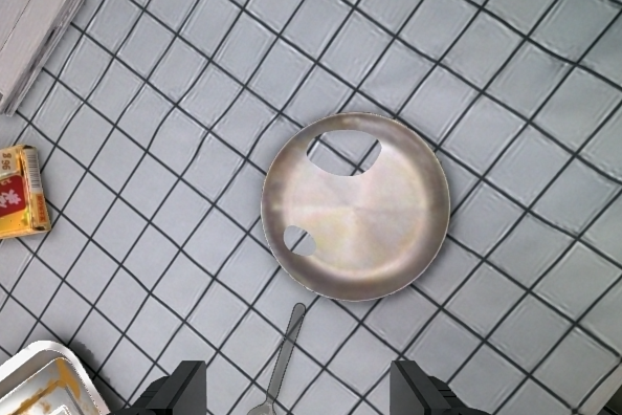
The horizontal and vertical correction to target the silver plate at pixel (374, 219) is 5.8 cm right and 4.8 cm up.
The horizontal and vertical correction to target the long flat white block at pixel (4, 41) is 25.9 cm left and 20.4 cm up.
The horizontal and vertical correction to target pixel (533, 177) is 16.5 cm right and 7.8 cm up.
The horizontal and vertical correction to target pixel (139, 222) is 13.6 cm left and 4.4 cm up.
